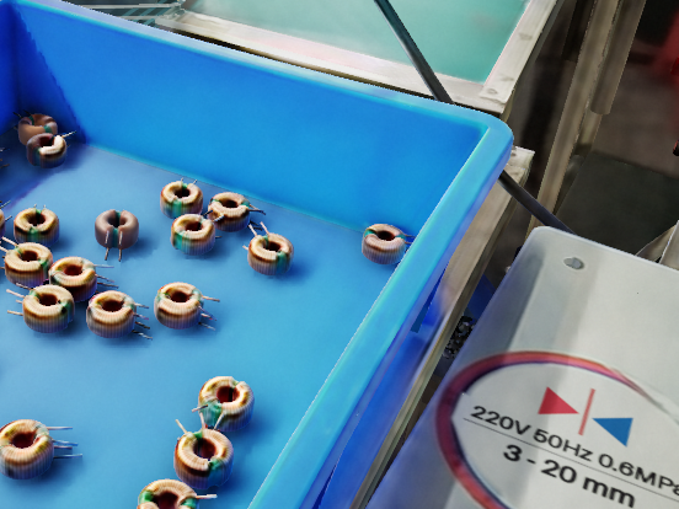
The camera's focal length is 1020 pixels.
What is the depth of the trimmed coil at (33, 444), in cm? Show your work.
Physical span ≈ 2.1 cm
Edges: (24, 419), (44, 473)
Apparent span = √((44 - 24)² + (473 - 419)²) = 58 px
Depth = focal length · physical span / apparent span = 1020 · 2.1 / 58 = 36.9 cm
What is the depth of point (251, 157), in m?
0.534
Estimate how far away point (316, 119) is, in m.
0.510
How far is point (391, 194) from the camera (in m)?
0.507
